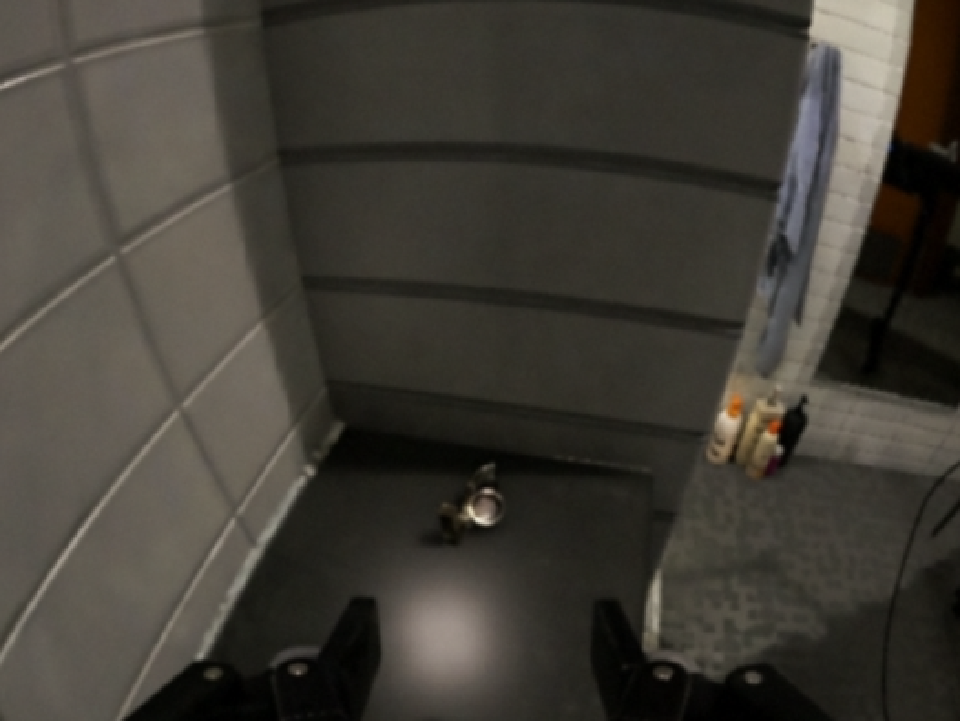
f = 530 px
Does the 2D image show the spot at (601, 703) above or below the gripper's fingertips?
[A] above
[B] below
B
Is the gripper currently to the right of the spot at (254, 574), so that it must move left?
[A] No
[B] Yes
B
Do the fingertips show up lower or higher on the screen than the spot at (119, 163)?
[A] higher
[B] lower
B
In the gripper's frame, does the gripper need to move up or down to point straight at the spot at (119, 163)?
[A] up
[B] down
A
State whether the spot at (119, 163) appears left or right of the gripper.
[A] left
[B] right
A
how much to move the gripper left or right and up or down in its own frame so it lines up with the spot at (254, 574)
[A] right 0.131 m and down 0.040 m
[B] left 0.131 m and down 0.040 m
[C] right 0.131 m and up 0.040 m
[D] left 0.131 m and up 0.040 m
B
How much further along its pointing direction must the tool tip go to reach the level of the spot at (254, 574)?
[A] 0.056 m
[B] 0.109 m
B
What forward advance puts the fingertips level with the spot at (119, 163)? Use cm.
0.9 cm.
